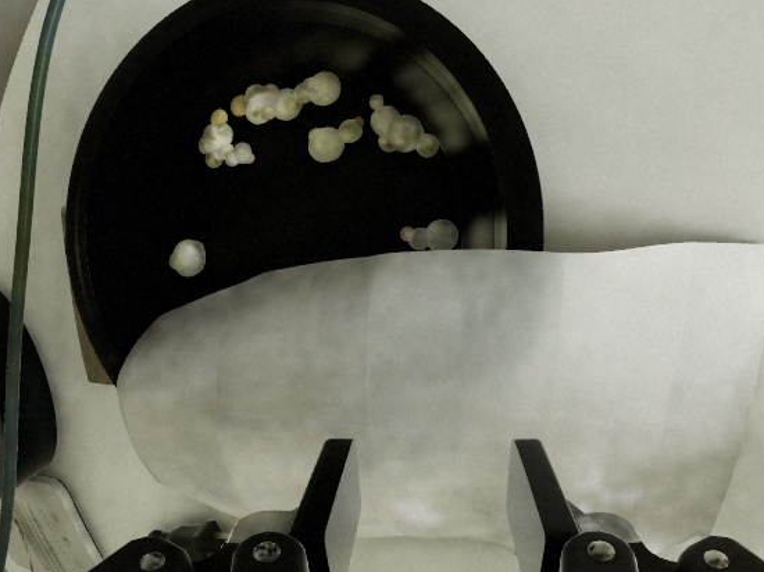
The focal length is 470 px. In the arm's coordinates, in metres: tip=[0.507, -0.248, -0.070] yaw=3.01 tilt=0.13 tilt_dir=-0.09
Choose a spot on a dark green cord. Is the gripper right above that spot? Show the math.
Dark green cord: at (47, 40)
Where the gripper would land: (444, 420)
Offset right in the picture ~ -0.198 m
Offset up in the picture ~ 0.162 m
Picture right, in the arm's axes = (cos(yaw), sin(yaw)) = (cos(3.01), sin(3.01)) = (-0.991, 0.131)
Picture up, in the arm's axes = (-sin(yaw), cos(yaw)) = (-0.131, -0.991)
Move = offset right * picture right + offset up * picture up = -0.198 * (-0.991, 0.131) + 0.162 * (-0.131, -0.991) = (0.175, -0.186) m
Target = tip + move = (0.507, -0.248) + (0.175, -0.186) = (0.682, -0.434) m
Length of the move = sqrt(0.175**2 + (-0.186)**2) = 0.255 m
Lined up (within 0.02 m)? 0.255 >= 0.02, so no
